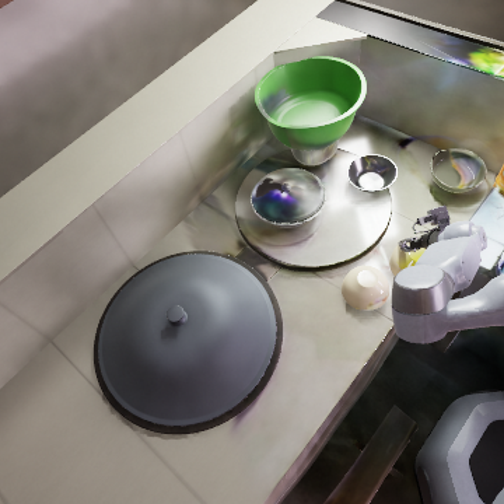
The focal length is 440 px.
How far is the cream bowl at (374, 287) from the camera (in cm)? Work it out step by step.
True span ≈ 13.3 cm
Edge pixels: (341, 288), (389, 288)
Span in the image = 389 − 341 = 48 px
Distance from the camera = focal length × true span ÷ span in the image = 440 × 13.3 ÷ 48 = 121.9 cm
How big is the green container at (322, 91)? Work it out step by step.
True span ≈ 32.7 cm
Edge pixels: (263, 116), (366, 91)
Span in the image = √((366 − 263)² + (116 − 91)²) = 106 px
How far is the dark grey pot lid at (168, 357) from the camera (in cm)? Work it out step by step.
True span ≈ 52.9 cm
Edge pixels: (121, 405), (252, 274)
Span in the image = √((252 − 121)² + (405 − 274)²) = 185 px
Distance from the camera = focal length × true span ÷ span in the image = 440 × 52.9 ÷ 185 = 125.8 cm
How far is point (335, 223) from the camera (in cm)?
144.7
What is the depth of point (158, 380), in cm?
119.4
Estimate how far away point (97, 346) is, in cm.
134.1
